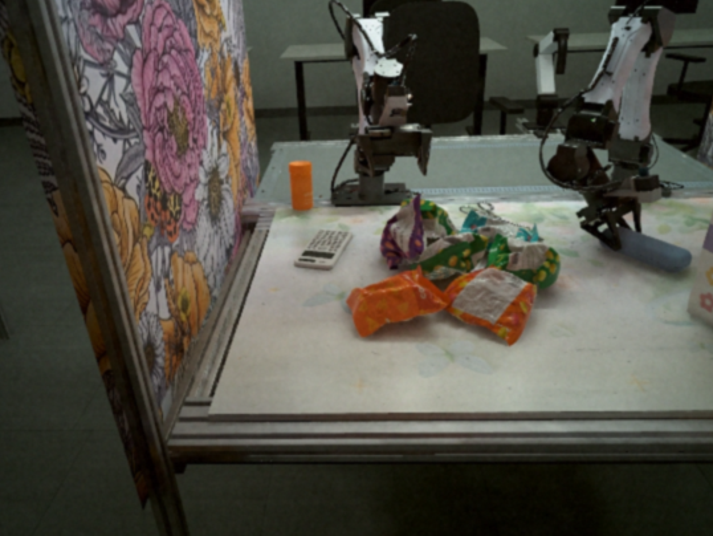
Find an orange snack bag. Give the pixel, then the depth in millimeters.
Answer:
(373, 307), 875 millimeters

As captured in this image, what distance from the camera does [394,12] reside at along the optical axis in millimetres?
2593

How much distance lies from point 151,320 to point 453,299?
46.3 cm

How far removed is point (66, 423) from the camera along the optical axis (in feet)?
5.833

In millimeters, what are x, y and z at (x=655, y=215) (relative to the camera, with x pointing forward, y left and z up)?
(1249, -658, 116)

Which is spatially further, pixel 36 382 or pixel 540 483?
pixel 36 382

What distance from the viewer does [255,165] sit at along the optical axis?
5.095 feet

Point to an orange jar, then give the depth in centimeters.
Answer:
(302, 198), 130.7 centimeters

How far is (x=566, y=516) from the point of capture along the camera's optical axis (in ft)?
4.778

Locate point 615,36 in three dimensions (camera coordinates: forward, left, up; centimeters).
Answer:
(108.6, -49.8, 44.6)

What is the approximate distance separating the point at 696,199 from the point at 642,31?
0.462 m

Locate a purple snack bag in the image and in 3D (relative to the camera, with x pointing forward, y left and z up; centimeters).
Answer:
(407, 232), at (103.5, -9.4, 6.5)

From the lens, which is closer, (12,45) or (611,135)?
(12,45)

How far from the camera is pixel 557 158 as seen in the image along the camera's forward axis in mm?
1051

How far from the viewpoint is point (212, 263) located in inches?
42.30

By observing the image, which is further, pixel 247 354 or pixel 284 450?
pixel 247 354

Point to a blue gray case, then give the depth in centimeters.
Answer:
(669, 254), 101.4 centimeters

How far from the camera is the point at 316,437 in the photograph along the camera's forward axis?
2.324ft

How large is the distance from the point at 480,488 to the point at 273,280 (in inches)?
35.87

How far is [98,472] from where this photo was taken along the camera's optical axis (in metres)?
1.600

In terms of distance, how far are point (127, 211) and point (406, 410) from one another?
43.6 cm

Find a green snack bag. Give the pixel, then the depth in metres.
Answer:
(448, 260), 0.953 metres
